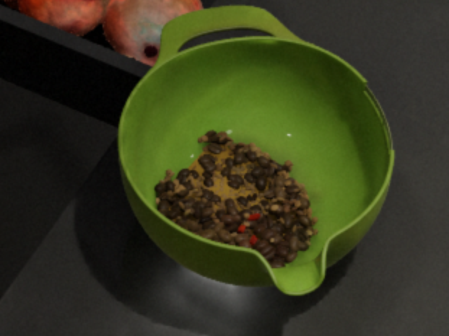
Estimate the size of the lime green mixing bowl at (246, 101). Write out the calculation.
Physical size ≈ 19.3 cm
Edges: (138, 83), (368, 229)
Size in pixels = √((368 - 138)² + (229 - 83)²) = 272 px
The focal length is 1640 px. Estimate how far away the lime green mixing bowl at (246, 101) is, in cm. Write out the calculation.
Depth = focal length × physical size / size in pixels = 1640 × 19.3 / 272 = 116.4 cm
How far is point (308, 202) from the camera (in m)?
1.15
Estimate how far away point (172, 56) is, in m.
1.15
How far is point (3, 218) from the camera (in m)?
2.26
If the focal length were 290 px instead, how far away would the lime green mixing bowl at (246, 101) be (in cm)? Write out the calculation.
Depth = focal length × physical size / size in pixels = 290 × 19.3 / 272 = 20.6 cm
